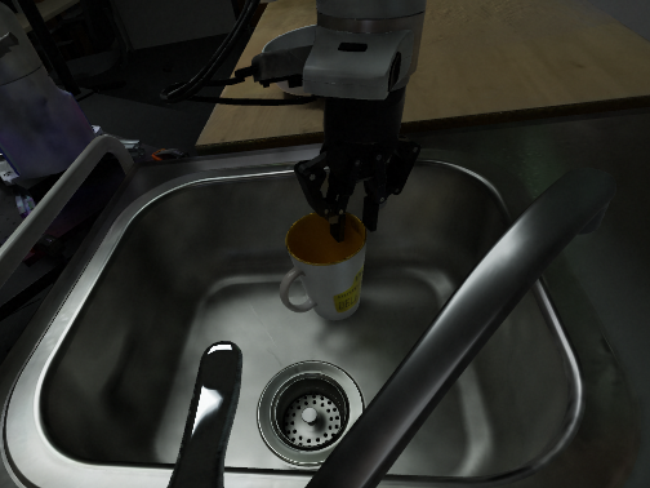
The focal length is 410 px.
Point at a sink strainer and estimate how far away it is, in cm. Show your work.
Location: (310, 398)
Edge pixels: (274, 413), (346, 413)
Apparent span = 346 - 274 = 72 px
True span ≈ 7.9 cm
Depth = focal length × true span / apparent span = 410 × 7.9 / 72 = 45.0 cm
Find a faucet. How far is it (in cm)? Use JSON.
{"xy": [361, 448], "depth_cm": 20.0}
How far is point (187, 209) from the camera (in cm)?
54.8
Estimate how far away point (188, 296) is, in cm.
58.3
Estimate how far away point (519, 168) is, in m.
0.44
